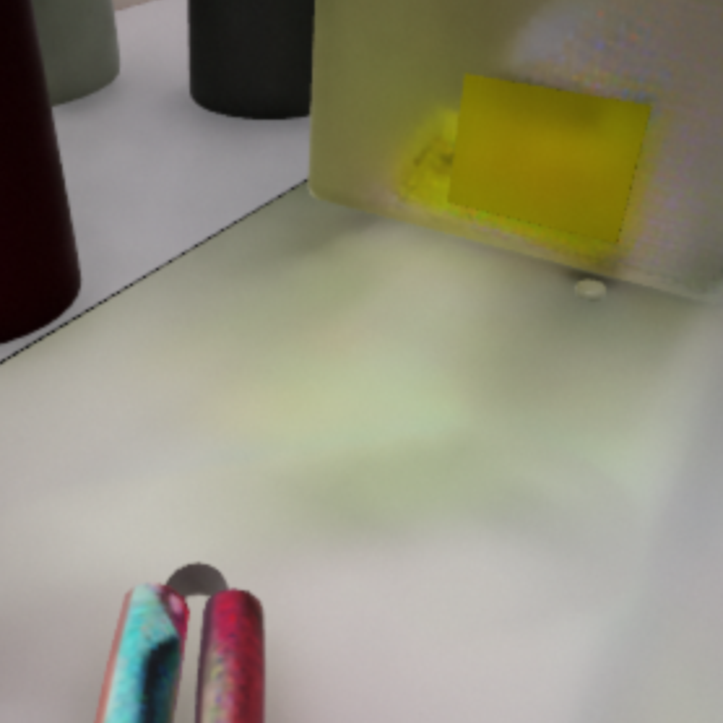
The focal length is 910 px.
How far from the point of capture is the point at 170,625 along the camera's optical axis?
12.2cm

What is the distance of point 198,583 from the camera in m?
0.135

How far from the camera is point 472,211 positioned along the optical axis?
0.812 ft

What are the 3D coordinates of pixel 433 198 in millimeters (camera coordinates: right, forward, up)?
(18, 251, 43)

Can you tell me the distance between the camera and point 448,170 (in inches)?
9.66

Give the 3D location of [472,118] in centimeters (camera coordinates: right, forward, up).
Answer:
(2.7, 23.5, 6.0)

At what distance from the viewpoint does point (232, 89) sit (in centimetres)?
32.7

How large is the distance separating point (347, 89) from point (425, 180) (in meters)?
0.032

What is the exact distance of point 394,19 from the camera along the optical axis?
234mm

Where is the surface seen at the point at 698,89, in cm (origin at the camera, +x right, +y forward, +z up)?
(7.1, 20.9, 5.8)

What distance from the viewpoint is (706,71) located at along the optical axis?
8.14 inches

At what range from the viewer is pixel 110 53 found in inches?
13.83

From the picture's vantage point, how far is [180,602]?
12.7 centimetres
